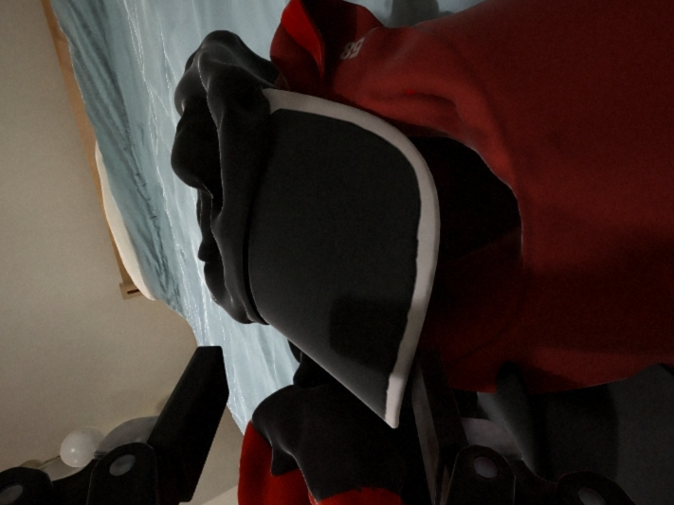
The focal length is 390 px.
Can you measure the point at (213,43) to the black cap at pixel (321,273) in inches? No need to be exact. Don't use digits.
=> Seven inches.
Which of the two, the point at (268,38) or the black cap at pixel (321,273), is further from the camera?
=> The point at (268,38).
Please tell me the depth of the point at (244,169) as seen from the camera. In inches, please. No need to be exact. Don't use digits.
=> Six inches.
Tell me the distance between the point at (314,11) and the point at (343,495). In inches, please. No need to be exact. Don't use digits.
=> Nine inches.
